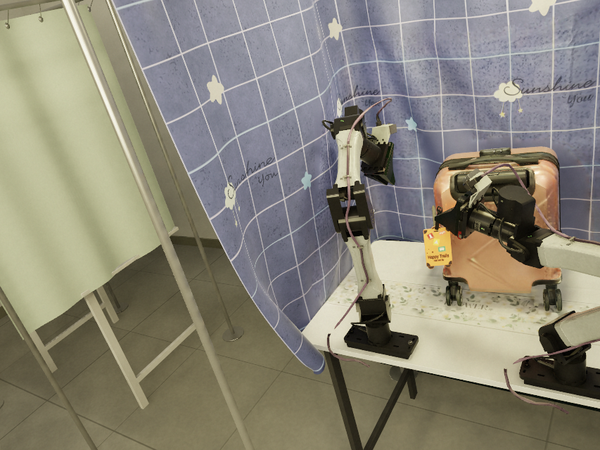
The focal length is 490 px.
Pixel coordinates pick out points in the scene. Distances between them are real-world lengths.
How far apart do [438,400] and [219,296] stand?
1260mm

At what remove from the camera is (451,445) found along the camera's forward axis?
73.69 inches

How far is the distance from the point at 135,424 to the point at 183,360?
17.35 inches

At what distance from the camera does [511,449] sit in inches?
70.76

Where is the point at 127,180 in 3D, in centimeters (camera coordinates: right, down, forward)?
(-78.2, -20.3, 224.5)

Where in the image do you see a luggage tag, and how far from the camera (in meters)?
[436,254], 1.269 meters

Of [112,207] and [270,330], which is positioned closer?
[112,207]

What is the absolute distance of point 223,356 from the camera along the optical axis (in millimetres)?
2687

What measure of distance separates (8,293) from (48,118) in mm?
696

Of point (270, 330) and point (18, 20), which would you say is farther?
point (270, 330)

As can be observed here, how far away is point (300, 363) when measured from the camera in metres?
2.491

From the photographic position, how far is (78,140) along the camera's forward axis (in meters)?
2.068

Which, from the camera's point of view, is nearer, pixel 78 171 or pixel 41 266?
pixel 41 266

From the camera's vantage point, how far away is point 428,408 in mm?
2052

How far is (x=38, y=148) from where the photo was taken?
1.912 meters

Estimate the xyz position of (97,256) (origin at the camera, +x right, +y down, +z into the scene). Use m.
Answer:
(-0.877, 0.139, 2.143)

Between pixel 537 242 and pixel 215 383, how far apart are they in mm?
1933

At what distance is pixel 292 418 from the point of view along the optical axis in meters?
2.182
